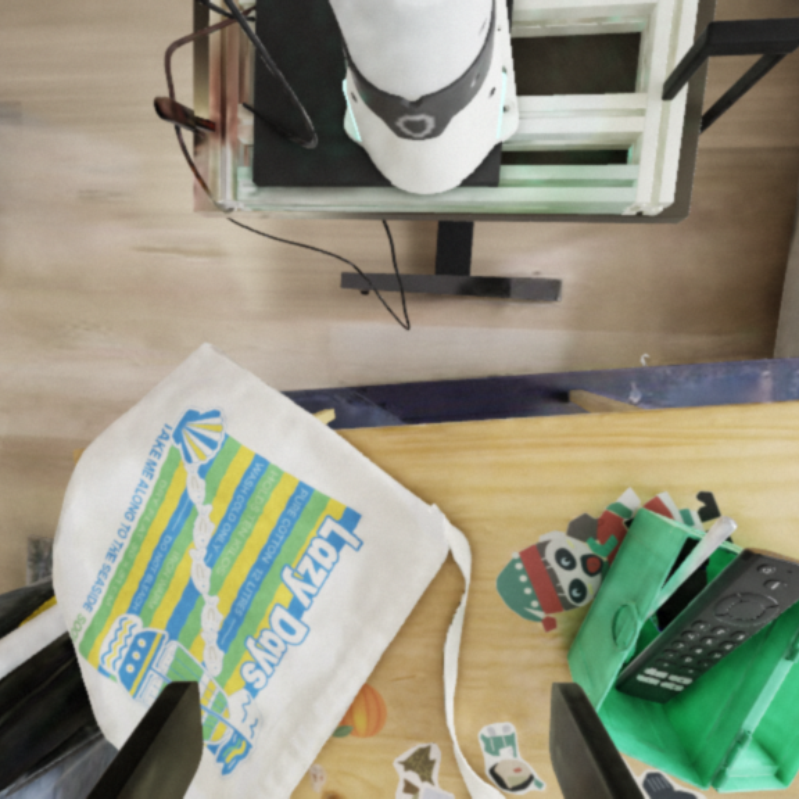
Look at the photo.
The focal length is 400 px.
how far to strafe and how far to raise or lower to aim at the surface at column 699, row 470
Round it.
8 in to the right, then 1 in up
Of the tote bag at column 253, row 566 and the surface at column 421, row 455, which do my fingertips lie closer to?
The surface at column 421, row 455
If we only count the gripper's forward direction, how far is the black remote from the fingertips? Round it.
4 in
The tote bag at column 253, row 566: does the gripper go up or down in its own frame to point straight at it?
Down
